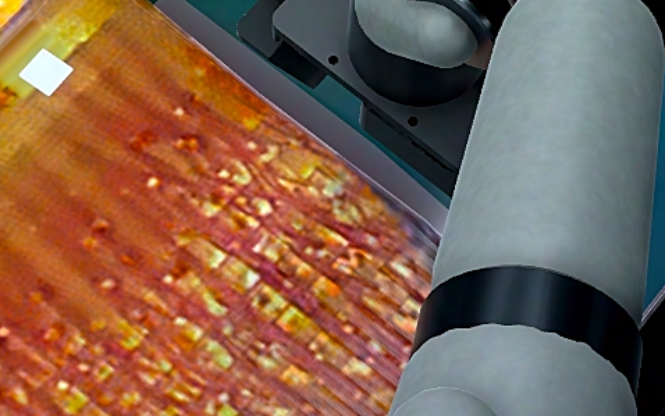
Q: Which is closest to the camera between the point at <536, 68> and the point at <153, 78>? Tell me briefly.
A: The point at <536, 68>, it seems.
Q: I'm checking: the point at <319, 273> further than 2m from the camera?
A: no
Q: How much farther than the point at <621, 113> is the white square label at pixel <45, 71> from the camera, in meters? Tell me briefly.
A: The white square label at pixel <45, 71> sits 0.487m further back.
Q: What's the z-distance of the point at <242, 265> from the camera, in meters? Tell me briefly.
A: Somewhere near 1.096m.
Q: How far does the camera sit from the point at <24, 324>, in meters? Tell me briefly.
A: 1.083m from the camera.
Q: Let me know the depth of the point at <664, 166>. Measure in meters. Tell me briefly.
A: Close to 1.135m.
Q: Tell me how far it is between the point at <621, 113> and the white square label at pixel <45, 71>. Measure in meters. Tell me briefly.
A: About 0.540m apart.
Q: Find the real distance, not the image one, between the point at <319, 273> and the point at <153, 78>. Measure in meters. Tell me briefly.
A: Around 0.135m.
